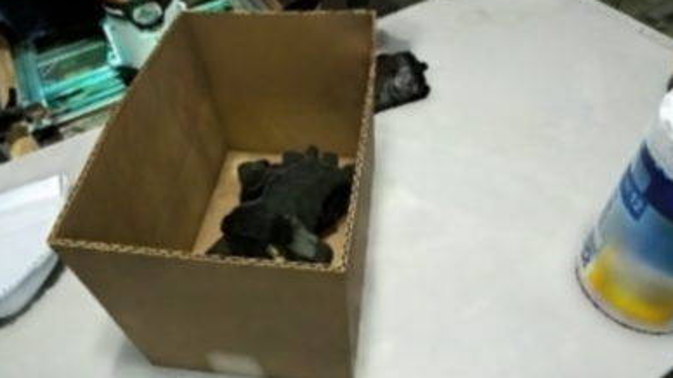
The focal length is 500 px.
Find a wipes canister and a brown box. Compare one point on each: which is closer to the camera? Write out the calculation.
Wipes canister: at (637, 247), depth ≈ 39.8 cm
Brown box: at (212, 75), depth ≈ 55.1 cm
Compare the depths: 39.8 < 55.1
Closer: wipes canister
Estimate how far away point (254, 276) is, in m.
0.302
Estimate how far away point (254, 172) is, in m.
0.545
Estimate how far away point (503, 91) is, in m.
0.695
